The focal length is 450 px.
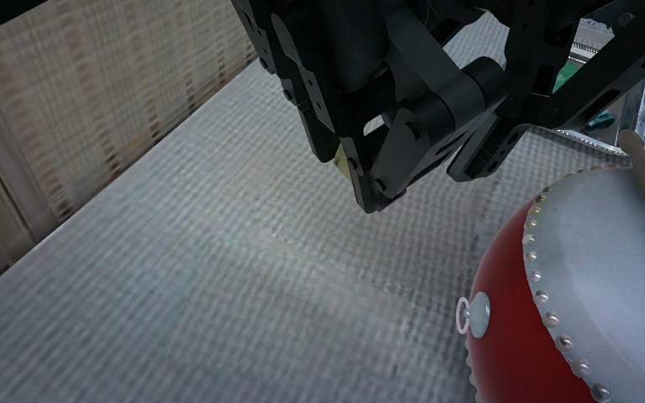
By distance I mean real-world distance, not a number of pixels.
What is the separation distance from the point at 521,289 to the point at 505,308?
15mm

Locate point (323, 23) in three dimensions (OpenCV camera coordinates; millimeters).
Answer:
(0, -47, 120)

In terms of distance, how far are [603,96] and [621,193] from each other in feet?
0.447

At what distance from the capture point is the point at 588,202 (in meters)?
0.279

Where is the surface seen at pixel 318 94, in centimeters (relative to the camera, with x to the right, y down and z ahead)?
(-0.1, -3.3, 13.9)

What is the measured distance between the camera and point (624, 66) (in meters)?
0.160

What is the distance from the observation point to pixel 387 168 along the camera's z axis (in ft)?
0.459

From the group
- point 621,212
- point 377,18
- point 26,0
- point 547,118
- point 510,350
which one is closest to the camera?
point 26,0

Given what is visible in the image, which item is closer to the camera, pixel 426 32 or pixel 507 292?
pixel 426 32

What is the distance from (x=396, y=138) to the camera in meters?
0.120

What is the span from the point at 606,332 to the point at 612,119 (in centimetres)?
45.0

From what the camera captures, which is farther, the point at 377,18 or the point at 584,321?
the point at 584,321

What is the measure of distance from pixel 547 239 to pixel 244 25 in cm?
20.1

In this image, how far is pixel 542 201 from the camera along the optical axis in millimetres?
291

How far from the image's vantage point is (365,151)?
16.0cm

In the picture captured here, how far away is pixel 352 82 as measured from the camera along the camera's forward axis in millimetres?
133

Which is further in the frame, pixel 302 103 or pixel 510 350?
pixel 510 350

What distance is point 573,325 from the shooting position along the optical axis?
22.8 centimetres

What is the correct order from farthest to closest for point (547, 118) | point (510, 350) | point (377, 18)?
point (510, 350) > point (547, 118) > point (377, 18)

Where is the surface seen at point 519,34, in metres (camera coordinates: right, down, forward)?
(0.079, -0.067, 0.182)

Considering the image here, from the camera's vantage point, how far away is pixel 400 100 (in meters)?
0.123

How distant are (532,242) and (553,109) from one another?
11.3 centimetres
